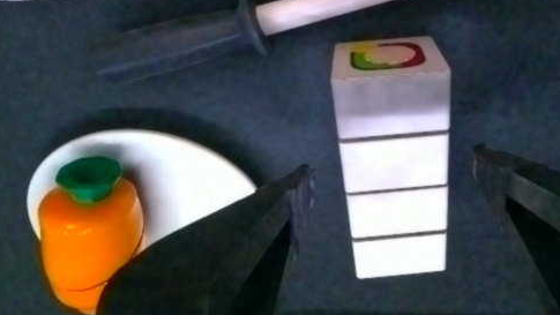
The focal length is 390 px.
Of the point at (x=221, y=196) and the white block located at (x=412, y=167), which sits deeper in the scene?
the point at (x=221, y=196)

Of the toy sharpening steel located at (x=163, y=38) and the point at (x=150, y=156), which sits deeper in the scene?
the point at (x=150, y=156)

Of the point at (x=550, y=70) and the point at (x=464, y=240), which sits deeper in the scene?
the point at (x=464, y=240)

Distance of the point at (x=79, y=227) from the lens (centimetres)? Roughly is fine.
about 17 centimetres

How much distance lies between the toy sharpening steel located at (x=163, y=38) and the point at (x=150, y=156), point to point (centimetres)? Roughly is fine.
about 6 centimetres

